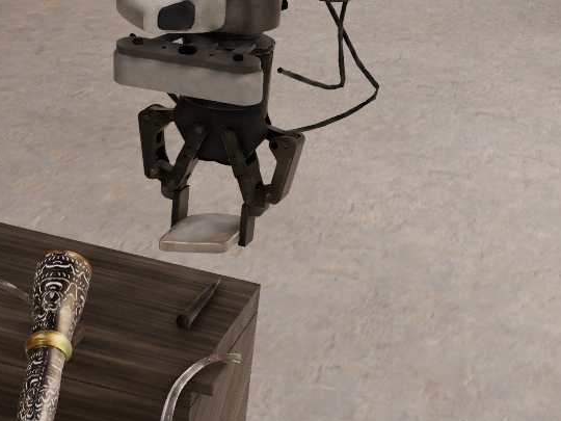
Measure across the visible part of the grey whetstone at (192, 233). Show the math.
Physical span ≈ 6.3 cm
Edge pixels: (165, 233), (239, 233)
Span in the image = 239 − 165 = 74 px
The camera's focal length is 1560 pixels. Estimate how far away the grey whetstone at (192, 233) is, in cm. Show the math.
Distance = focal length × physical span / span in the image = 1560 × 6.3 / 74 = 132.8 cm
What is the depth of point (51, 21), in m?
3.171
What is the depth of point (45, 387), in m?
1.201
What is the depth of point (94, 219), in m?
2.311
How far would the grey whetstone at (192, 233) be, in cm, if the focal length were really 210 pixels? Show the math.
Distance = focal length × physical span / span in the image = 210 × 6.3 / 74 = 17.9 cm
